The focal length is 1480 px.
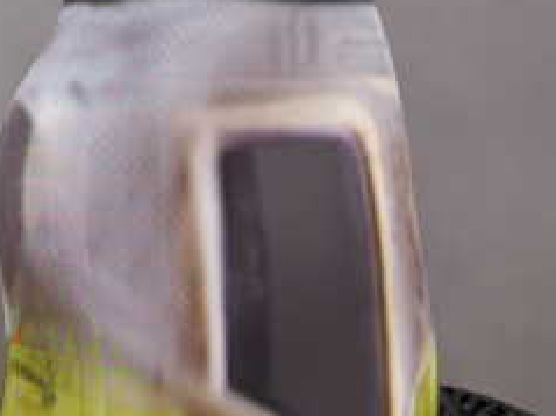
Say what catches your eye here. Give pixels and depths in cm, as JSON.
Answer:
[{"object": "yellow power drill", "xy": [203, 80], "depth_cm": 16.8}]

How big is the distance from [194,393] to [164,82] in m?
0.035

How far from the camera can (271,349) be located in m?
0.169

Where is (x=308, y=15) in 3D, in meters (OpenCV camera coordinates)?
(0.004, -0.023, 0.173)

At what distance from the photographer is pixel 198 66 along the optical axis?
168 mm

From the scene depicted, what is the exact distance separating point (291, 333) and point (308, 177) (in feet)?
0.059

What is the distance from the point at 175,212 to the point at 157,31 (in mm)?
22

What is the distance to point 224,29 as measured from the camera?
0.169m

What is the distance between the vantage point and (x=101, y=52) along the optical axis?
0.172 metres

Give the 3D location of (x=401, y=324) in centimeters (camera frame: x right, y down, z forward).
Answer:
(1.5, 1.4, 17.8)

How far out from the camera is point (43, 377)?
182 mm

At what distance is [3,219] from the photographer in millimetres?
177

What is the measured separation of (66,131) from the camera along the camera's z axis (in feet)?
0.556

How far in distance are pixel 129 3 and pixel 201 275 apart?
1.33 inches

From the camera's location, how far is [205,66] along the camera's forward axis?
16.8 cm
